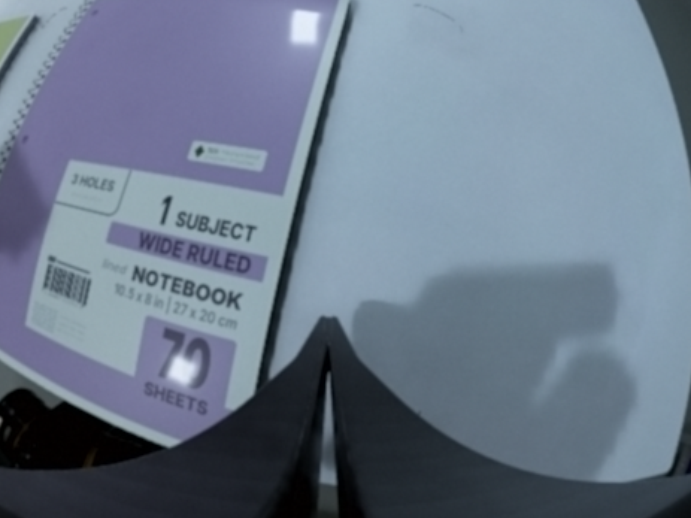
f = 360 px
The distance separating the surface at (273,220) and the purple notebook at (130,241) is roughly 3 inches.
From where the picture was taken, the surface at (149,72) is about 6 inches away.
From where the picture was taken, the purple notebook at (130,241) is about 6 inches away.
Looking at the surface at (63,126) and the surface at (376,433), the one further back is the surface at (63,126).
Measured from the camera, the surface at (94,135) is 6 inches away.
